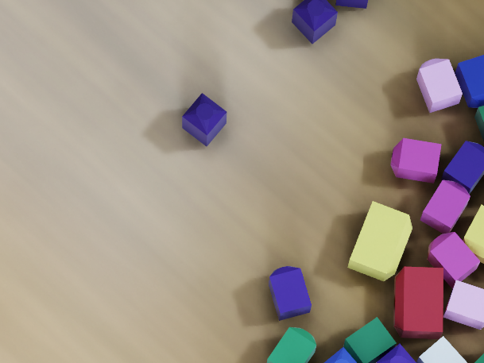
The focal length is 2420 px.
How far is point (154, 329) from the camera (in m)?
0.600
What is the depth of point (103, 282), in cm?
60.3
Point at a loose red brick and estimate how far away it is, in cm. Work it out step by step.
Position in the image: (408, 309)
Edges: (417, 338), (419, 267)
Apparent span = √((419 - 417)² + (338 - 267)²) = 71 px
True span ≈ 1.8 cm
Distance = focal length · true span / apparent span = 2420 · 1.8 / 71 = 61.4 cm
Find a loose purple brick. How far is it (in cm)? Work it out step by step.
Position in the image: (288, 305)
Edges: (281, 267), (296, 316)
Apparent span = √((296 - 281)² + (316 - 267)²) = 51 px
True span ≈ 1.3 cm
Distance = focal length · true span / apparent span = 2420 · 1.3 / 51 = 61.7 cm
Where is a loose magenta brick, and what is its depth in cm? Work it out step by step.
Position in the image: (451, 200)
Edges: (432, 227), (459, 184)
Apparent span = √((459 - 432)² + (227 - 184)²) = 51 px
True span ≈ 1.3 cm
Distance = focal length · true span / apparent span = 2420 · 1.3 / 51 = 61.7 cm
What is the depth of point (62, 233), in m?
0.606
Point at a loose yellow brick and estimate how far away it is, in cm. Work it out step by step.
Position in the image: (379, 239)
Edges: (368, 275), (394, 209)
Apparent span = √((394 - 368)² + (275 - 209)²) = 71 px
True span ≈ 1.7 cm
Distance = focal length · true span / apparent span = 2420 · 1.7 / 71 = 57.9 cm
